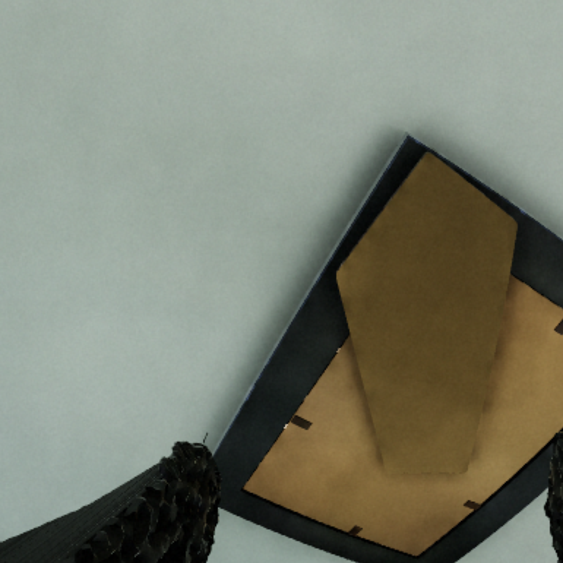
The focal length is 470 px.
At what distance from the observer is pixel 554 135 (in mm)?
134

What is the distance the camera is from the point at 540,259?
0.140 m

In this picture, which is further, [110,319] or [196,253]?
[110,319]

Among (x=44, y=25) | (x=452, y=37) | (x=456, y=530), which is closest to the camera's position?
(x=452, y=37)

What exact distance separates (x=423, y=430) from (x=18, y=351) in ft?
0.663

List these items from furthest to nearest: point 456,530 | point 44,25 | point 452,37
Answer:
point 456,530, point 44,25, point 452,37

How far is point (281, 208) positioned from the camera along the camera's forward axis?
164 mm

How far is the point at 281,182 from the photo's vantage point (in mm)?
161

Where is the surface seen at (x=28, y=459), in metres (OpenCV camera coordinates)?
(-0.168, 0.111, 0.263)

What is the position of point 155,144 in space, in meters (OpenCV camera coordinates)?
(-0.047, -0.049, 0.164)

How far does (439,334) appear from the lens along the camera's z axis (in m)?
0.152

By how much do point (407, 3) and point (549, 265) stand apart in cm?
9.9

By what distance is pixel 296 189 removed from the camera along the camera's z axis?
6.32 inches

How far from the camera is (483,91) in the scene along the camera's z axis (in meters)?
0.134

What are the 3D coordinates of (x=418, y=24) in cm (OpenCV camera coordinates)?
(4.0, -8.2, 13.0)

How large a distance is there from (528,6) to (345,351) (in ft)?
0.448

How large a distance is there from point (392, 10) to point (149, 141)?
0.095 meters

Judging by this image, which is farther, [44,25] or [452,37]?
[44,25]

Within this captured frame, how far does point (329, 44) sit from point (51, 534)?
0.146 metres

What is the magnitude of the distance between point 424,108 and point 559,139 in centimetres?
4.8

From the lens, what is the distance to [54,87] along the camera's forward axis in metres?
0.162

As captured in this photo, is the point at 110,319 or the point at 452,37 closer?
the point at 452,37

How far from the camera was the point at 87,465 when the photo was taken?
0.819ft
